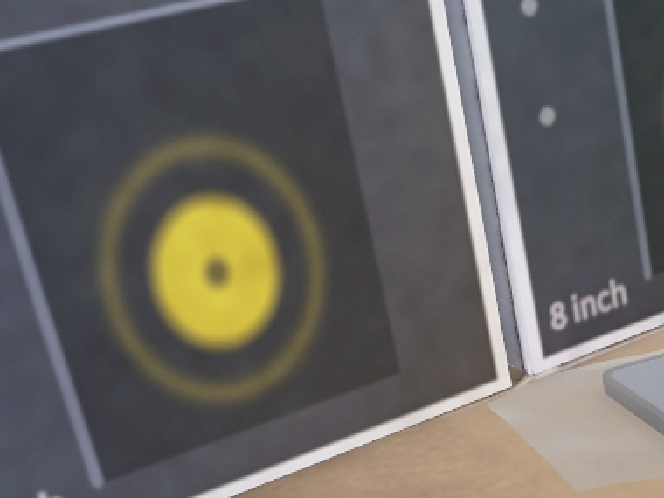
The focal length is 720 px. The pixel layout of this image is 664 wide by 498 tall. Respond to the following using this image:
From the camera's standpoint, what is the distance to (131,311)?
31.6 cm

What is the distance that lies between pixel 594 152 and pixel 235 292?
0.686 ft

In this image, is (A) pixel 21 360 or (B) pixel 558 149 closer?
(A) pixel 21 360

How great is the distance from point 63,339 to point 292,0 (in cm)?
18.0

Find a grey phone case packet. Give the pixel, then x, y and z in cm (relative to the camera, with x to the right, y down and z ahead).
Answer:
(587, 415), at (11.7, 7.6, 33.4)

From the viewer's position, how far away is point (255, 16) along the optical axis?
320 mm

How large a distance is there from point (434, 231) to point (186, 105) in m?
0.135

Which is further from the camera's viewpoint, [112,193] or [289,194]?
[289,194]

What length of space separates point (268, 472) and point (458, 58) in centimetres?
23.2

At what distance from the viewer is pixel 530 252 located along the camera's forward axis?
0.388 m

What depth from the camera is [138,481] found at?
0.326 m

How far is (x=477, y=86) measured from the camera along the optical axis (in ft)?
1.222

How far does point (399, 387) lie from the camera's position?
1.200ft

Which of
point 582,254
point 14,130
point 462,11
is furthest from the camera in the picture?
point 582,254

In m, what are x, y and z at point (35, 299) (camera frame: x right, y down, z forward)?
(-0.126, 0.022, 0.302)

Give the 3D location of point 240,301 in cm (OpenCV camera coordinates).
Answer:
(-4.2, 2.4, 33.3)

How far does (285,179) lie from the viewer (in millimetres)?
333

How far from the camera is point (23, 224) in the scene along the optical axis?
297mm
